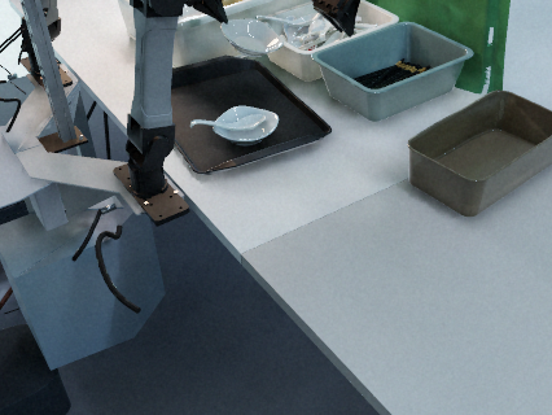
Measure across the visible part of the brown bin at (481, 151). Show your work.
True size ≈ 19.2 cm
Opposite edges: (460, 109), (514, 189)
Size in the image = sqrt((514 - 460)^2 + (189 - 109)^2) = 97 px
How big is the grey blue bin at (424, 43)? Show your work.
True size ≈ 31.1 cm
Opposite edges: (329, 93), (457, 42)
Size in the image = sqrt((457 - 329)^2 + (93 - 42)^2) = 138 px
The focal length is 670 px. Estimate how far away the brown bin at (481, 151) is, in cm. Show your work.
Depth = focal length * true size / size in the image = 670 * 19.2 / 97 = 132.6 cm
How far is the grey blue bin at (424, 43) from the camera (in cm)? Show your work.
Depth = focal length * true size / size in the image = 670 * 31.1 / 138 = 151.0 cm
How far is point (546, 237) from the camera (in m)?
1.129
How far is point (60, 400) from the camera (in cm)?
166.6
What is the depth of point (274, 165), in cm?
131.6
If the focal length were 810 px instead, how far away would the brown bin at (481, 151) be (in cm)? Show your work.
Depth = focal length * true size / size in the image = 810 * 19.2 / 97 = 160.3 cm
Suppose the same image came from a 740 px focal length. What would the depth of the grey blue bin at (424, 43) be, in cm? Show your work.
Depth = focal length * true size / size in the image = 740 * 31.1 / 138 = 166.8 cm
